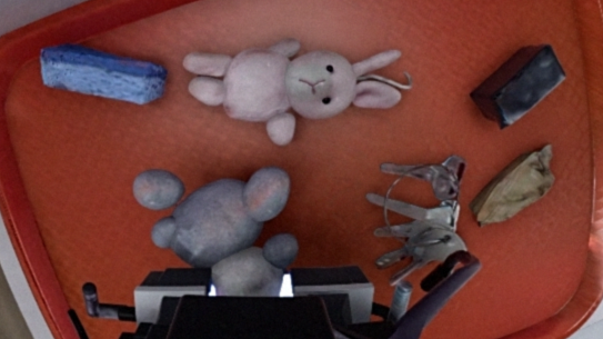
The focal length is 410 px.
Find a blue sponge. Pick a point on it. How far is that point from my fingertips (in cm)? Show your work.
Where the fingertips would meet: pixel (249, 285), depth ≈ 16.7 cm
Blue sponge: pixel (77, 67), depth ≈ 20.4 cm
Ahead = object depth - fingertip depth = 20.4 - 16.7 = 3.7 cm
Right of the fingertips ≈ -9.1 cm
Down from the fingertips ≈ -9.8 cm
Distance = √(ahead² + right² + down²) = √(3.7² + (-9.1)² + (-9.8)²) = 13.9 cm
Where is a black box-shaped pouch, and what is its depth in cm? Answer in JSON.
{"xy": [531, 71], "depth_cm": 17.2}
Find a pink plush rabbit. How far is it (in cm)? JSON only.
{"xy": [274, 81], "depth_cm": 20.0}
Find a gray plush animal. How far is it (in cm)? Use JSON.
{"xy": [235, 207], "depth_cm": 15.9}
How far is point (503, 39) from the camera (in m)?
0.207
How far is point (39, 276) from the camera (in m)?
0.245
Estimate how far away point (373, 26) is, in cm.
21.4
